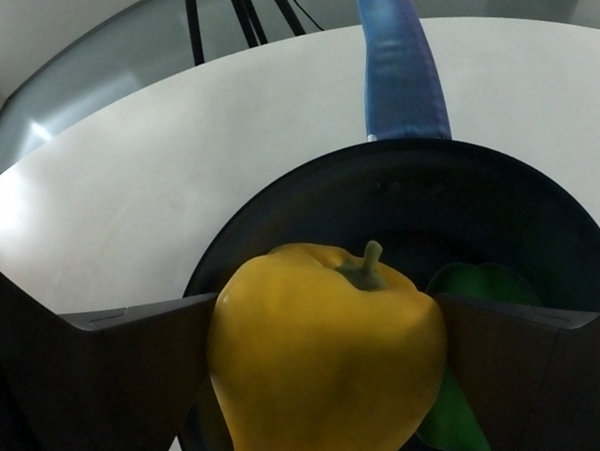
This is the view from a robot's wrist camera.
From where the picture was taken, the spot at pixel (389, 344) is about 6 cm away.
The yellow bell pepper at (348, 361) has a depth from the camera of 6 cm.
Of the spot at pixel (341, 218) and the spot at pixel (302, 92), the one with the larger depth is the spot at pixel (302, 92).
